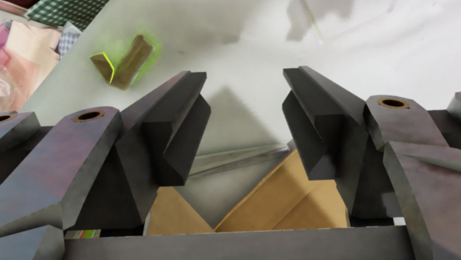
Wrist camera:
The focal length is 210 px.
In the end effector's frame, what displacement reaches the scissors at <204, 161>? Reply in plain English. Travel 3.5 centimeters to the left, 7.6 centimeters down and 4.3 centimeters forward.
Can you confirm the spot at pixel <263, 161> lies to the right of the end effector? yes
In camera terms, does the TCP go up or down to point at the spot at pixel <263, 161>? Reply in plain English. Looks like down.
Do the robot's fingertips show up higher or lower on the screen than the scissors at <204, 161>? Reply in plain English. In the shot, the robot's fingertips appear higher than the scissors at <204, 161>.
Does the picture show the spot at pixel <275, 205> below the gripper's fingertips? Yes.
